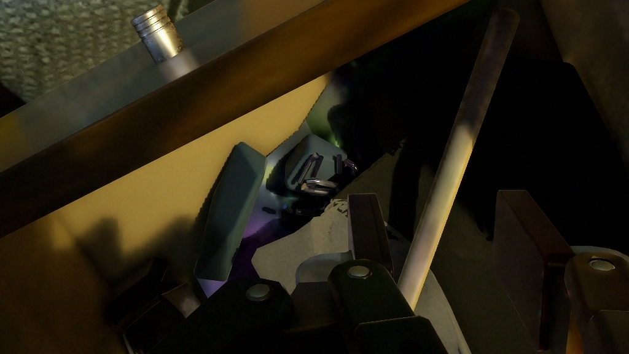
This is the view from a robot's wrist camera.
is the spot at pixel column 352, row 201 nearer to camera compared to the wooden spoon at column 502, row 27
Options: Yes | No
Yes
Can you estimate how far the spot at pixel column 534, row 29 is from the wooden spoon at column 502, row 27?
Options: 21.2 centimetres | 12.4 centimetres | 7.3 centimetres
7.3 centimetres
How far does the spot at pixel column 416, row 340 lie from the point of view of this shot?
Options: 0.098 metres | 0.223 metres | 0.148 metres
0.098 metres
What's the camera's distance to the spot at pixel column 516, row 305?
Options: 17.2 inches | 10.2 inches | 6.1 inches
6.1 inches
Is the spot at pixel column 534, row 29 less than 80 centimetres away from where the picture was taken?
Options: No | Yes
Yes
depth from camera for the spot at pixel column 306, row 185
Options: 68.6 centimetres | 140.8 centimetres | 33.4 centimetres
33.4 centimetres
